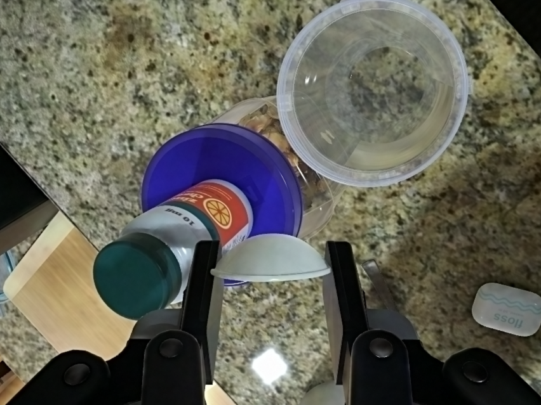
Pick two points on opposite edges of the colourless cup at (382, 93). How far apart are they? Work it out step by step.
Actual size ~ 10.7 cm
Endpoints: (276, 93), (471, 93)
Apparent size = 471 - 276 = 195 px
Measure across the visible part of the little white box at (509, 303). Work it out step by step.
Actual size ~ 4.4 cm
Endpoints: (502, 331), (514, 287)
Apparent size = sqrt((514 - 502)**2 + (331 - 287)**2) = 46 px
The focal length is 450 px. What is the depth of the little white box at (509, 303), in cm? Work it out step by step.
Depth = focal length * actual size / apparent size = 450 * 4.4 / 46 = 43.0 cm
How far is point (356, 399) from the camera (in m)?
0.087
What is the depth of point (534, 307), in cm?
40.8
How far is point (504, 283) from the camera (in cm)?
43.1
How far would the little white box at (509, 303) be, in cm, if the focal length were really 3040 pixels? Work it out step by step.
Depth = focal length * actual size / apparent size = 3040 * 4.4 / 46 = 290.8 cm
